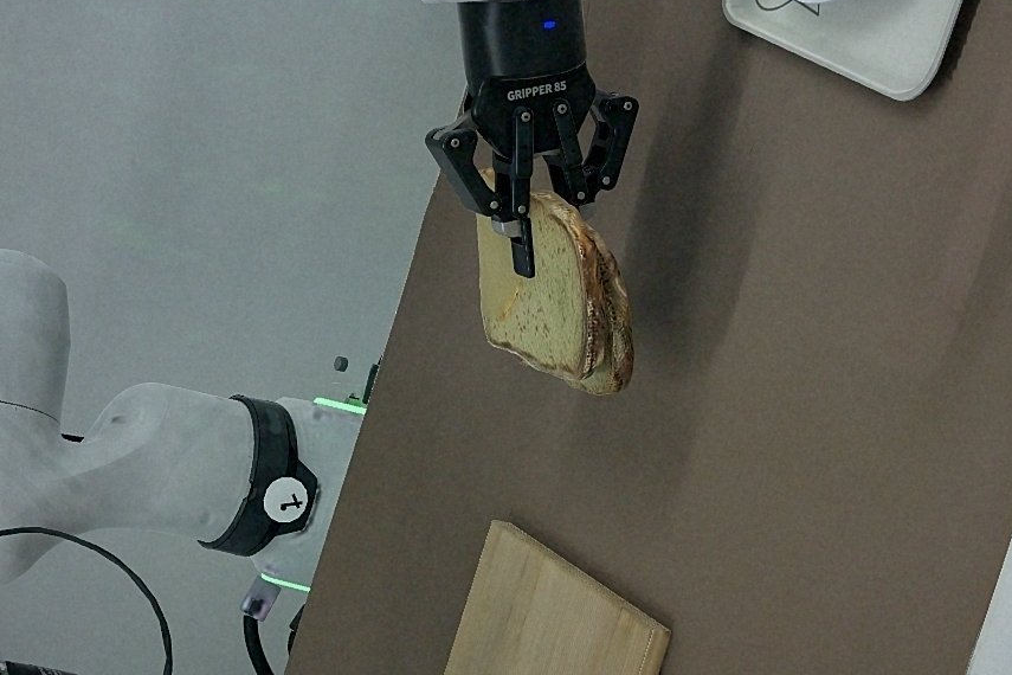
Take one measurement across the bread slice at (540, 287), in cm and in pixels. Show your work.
Physical size ≈ 11.5 cm
Edge pixels: (536, 189), (545, 372)
Apparent size = √((545 - 536)² + (372 - 189)²) = 183 px
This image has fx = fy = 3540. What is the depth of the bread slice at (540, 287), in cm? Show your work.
Distance = focal length · physical size / apparent size = 3540 · 11.5 / 183 = 222.5 cm
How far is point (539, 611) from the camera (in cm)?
226.4
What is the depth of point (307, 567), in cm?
272.3
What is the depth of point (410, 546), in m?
2.475
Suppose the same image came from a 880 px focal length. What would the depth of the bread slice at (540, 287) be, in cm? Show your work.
Distance = focal length · physical size / apparent size = 880 · 11.5 / 183 = 55.3 cm
